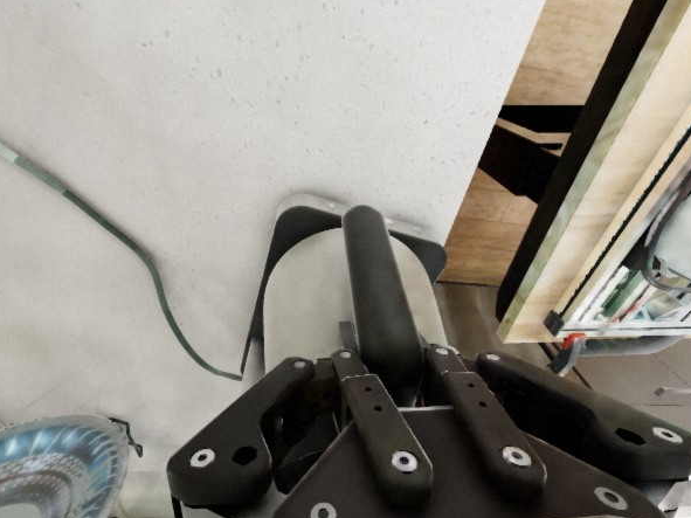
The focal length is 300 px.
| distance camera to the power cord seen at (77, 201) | 27 cm |
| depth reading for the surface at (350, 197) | 30 cm |
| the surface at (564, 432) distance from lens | 10 cm |
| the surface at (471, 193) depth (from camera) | 133 cm |
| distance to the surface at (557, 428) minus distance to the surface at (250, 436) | 3 cm |
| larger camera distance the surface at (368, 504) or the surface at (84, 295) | the surface at (84, 295) |
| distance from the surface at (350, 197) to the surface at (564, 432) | 24 cm |
